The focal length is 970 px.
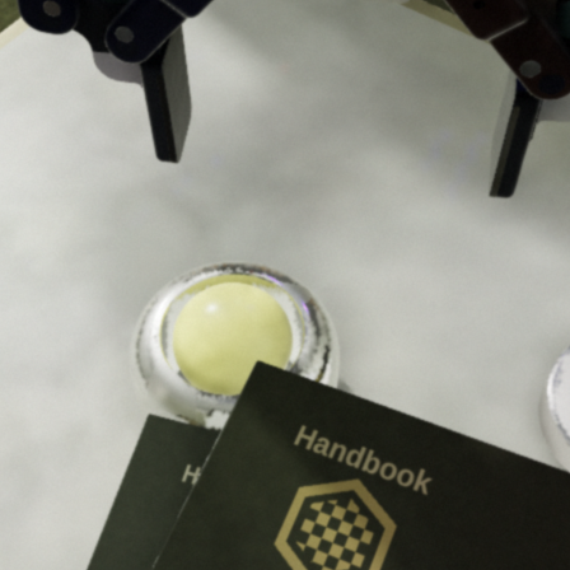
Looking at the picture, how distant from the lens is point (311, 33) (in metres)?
0.494

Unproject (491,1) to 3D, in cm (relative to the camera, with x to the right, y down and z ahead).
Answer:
(4.2, -5.8, 20.3)

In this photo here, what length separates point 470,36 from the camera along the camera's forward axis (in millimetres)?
492

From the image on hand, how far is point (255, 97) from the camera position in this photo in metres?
0.468

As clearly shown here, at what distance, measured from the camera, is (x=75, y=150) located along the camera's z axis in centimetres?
44.9

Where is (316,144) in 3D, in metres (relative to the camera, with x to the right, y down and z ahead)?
(0.014, -0.065, 0.450)

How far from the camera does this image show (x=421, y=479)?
21.4cm

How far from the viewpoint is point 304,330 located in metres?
0.334

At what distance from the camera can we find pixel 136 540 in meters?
0.251

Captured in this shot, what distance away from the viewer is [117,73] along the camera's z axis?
246 millimetres

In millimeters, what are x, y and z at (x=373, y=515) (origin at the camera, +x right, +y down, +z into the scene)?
(19, 50, 209)

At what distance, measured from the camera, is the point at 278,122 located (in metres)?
0.458

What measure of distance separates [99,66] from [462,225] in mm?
217
